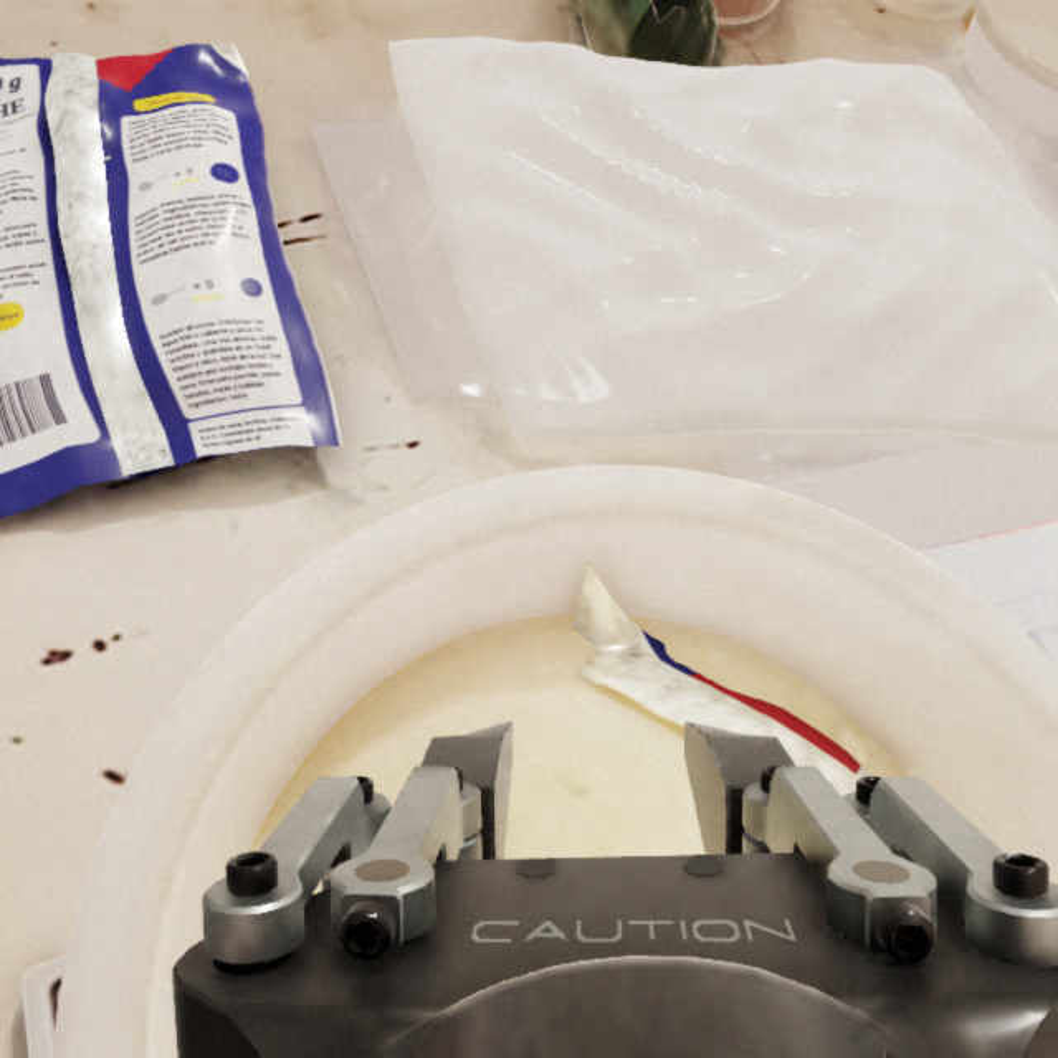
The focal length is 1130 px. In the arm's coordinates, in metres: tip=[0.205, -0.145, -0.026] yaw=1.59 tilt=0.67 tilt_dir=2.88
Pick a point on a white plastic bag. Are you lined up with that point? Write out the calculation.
White plastic bag: pixel (774, 207)
Spot straight below the gripper: (547, 810)
Gap right in the picture ≈ 0.117 m
Gap up in the picture ≈ 0.297 m
Picture right, in the arm's axes = (cos(yaw), sin(yaw)) = (cos(1.59), sin(1.59)) = (-0.019, 1.000)
Picture up, in the arm's axes = (-sin(yaw), cos(yaw)) = (-1.000, -0.019)
Move = gap right × picture right + gap up × picture up = 0.117 × (-0.019, 1.000) + 0.297 × (-1.000, -0.019) = (-0.299, 0.111) m
Goal = tip + move = (0.205, -0.145) + (-0.299, 0.111) = (-0.094, -0.034) m
Length of the move = √((-0.299)² + 0.111²) = 0.319 m
Lined up (within 0.02 m)? 0.319 ≥ 0.02, so no
